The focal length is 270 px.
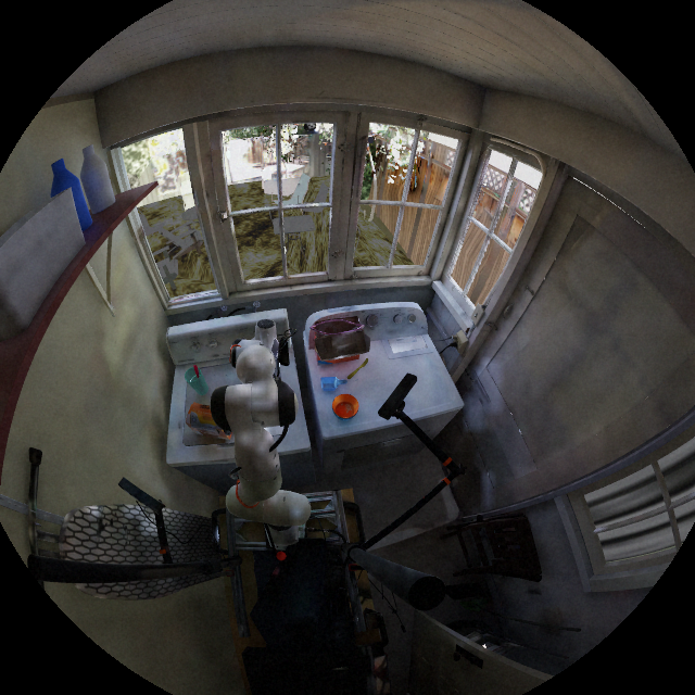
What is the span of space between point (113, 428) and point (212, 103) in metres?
1.25

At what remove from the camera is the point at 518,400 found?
1.13 metres

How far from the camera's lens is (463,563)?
4.537ft

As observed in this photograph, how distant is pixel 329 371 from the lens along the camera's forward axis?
134.4cm

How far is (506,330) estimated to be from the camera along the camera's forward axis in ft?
3.83

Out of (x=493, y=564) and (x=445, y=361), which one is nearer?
(x=493, y=564)

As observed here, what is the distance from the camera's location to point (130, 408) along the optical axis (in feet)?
2.77

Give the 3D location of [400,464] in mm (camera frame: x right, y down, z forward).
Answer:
(408, 904, 1915)

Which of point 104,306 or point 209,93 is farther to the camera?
point 104,306

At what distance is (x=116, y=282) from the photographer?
2.666 feet

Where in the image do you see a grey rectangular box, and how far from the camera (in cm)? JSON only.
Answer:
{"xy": [60, 252], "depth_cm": 29.8}

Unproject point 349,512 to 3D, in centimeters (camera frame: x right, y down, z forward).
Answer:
(0.7, 69.7, 98.9)

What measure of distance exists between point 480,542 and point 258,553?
4.170 feet

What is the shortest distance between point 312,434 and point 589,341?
190.7 centimetres

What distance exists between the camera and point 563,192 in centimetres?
66.8

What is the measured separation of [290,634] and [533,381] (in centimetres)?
147.5

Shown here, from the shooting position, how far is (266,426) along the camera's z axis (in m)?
0.59

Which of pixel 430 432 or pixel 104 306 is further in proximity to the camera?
pixel 430 432
